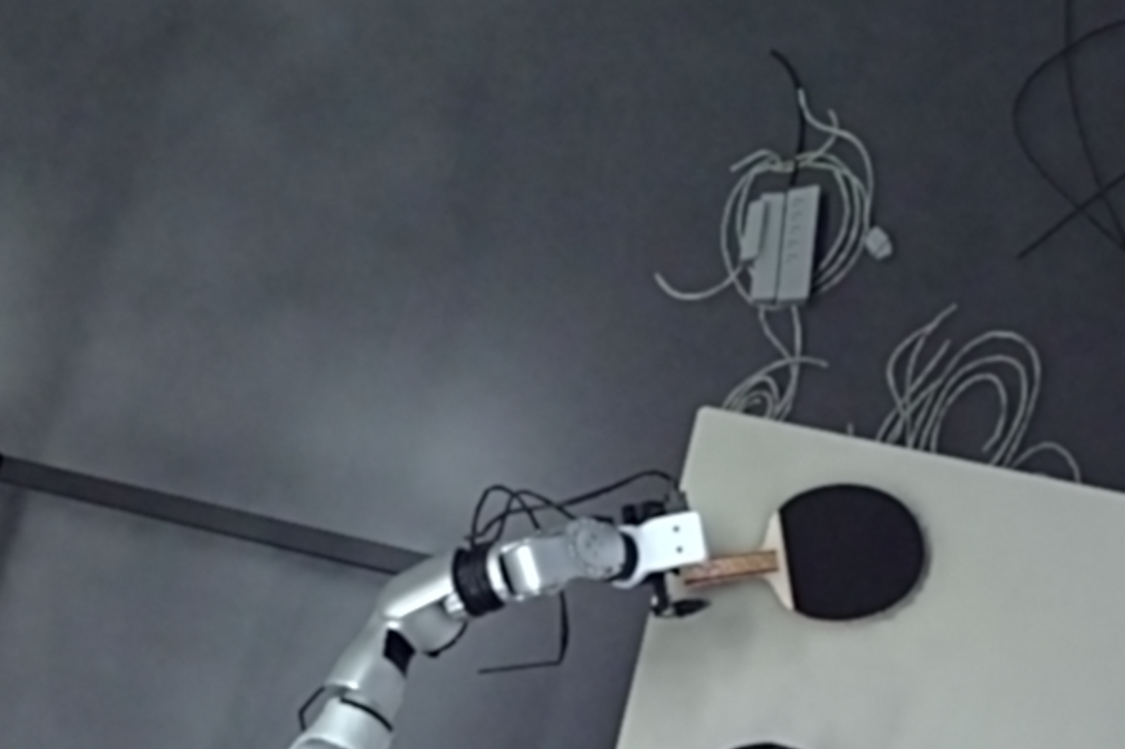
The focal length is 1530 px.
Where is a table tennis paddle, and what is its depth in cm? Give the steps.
Position in the image: (833, 569)
Endpoints: (803, 490), (803, 617)
Span in pixels = 617 − 490 = 127 px
Real span ≈ 13.4 cm
Distance = focal length × real span ÷ span in pixels = 1530 × 13.4 ÷ 127 = 161.4 cm
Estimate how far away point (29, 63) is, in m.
2.672
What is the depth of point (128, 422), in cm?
252.8
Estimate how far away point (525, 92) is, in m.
2.582
